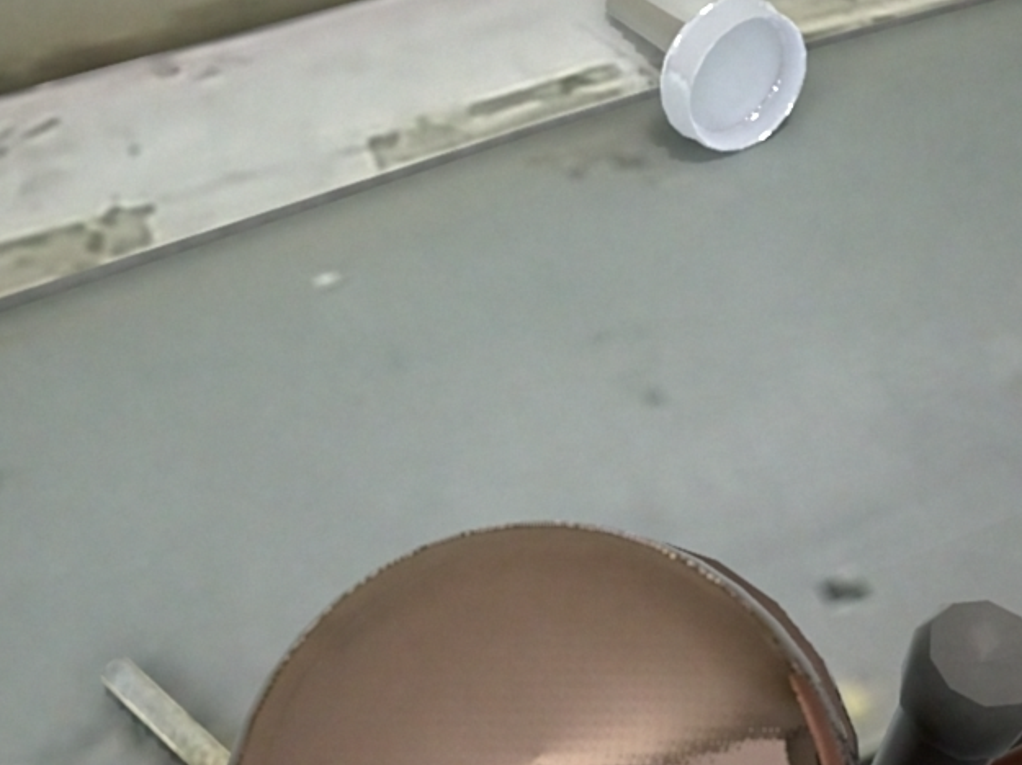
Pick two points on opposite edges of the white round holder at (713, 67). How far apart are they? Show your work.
True size ≈ 4.7 cm
Opposite edges: (698, 141), (707, 5)
Size in the image = √((707 - 698)² + (141 - 5)²) = 136 px
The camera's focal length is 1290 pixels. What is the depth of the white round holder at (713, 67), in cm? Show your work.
Distance = focal length · true size / size in the image = 1290 · 4.7 / 136 = 44.6 cm
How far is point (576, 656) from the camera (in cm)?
10.0
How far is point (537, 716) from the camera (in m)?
0.097
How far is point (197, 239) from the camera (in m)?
0.430
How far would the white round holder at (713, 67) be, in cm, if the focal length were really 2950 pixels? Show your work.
Distance = focal length · true size / size in the image = 2950 · 4.7 / 136 = 101.9 cm
